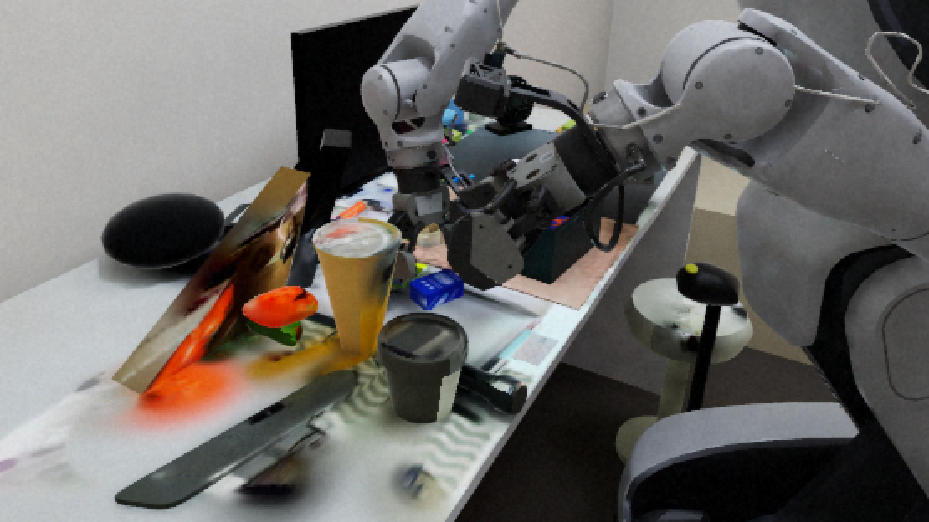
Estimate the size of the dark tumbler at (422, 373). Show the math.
True size: about 11.3 cm
Edges: (422, 313), (422, 423)
Size in pixels = 423 - 313 = 110 px
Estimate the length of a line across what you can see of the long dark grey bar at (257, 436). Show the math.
True size: about 27.3 cm
Edges: (133, 506), (373, 371)
Size in pixels = sqrt((373 - 133)^2 + (506 - 371)^2) = 275 px
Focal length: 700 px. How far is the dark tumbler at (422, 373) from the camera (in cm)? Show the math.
Depth = focal length * true size / size in pixels = 700 * 11.3 / 110 = 71.9 cm
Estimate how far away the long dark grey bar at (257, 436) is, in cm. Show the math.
Depth = focal length * true size / size in pixels = 700 * 27.3 / 275 = 69.5 cm
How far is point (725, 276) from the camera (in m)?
1.292
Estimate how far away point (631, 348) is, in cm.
189.3
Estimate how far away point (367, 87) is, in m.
0.875
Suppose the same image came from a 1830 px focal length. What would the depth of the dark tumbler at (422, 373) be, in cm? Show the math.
Depth = focal length * true size / size in pixels = 1830 * 11.3 / 110 = 188.0 cm
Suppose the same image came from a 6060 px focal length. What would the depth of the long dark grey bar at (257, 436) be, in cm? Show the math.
Depth = focal length * true size / size in pixels = 6060 * 27.3 / 275 = 601.6 cm
